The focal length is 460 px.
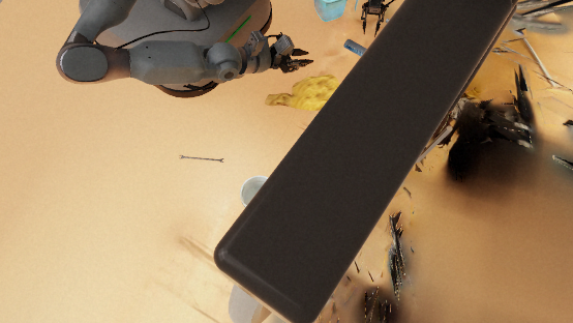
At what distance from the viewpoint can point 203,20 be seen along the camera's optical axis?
1.565 metres

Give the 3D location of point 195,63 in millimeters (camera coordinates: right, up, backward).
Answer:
(-226, 245, -1133)

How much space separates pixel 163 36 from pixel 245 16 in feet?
0.977

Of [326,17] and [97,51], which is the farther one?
[326,17]

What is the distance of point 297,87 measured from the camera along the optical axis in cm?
175.5

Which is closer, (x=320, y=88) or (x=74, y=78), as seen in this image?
(x=74, y=78)

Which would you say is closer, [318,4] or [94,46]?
[94,46]

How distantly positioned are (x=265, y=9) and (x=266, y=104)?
0.353 meters

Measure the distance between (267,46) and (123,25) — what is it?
613 mm

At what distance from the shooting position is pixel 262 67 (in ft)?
4.129

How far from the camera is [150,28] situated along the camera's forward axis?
1552 mm

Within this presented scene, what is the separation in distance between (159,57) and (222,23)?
52.9 cm

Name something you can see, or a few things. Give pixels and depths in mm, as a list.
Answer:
- yellow rag (317, 91): 1734 mm

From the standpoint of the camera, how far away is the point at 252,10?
5.369ft

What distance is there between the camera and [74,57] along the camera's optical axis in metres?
0.995

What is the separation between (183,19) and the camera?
5.136 feet

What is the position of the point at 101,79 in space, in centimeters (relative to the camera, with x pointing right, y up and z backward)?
(-42.0, 18.7, -103.2)

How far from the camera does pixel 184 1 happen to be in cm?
150.4
